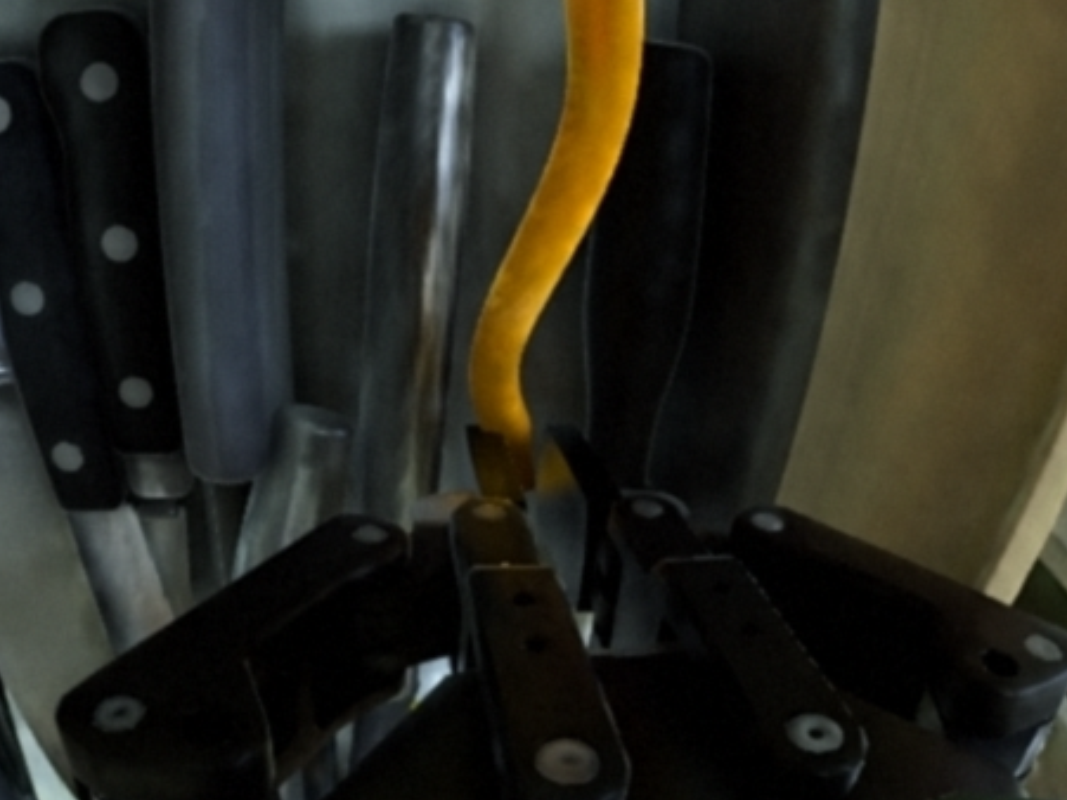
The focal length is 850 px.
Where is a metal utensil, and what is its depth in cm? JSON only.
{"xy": [415, 413], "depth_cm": 17.6}
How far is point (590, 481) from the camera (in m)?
0.144
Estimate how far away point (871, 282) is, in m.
0.174
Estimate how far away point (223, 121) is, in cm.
13.6
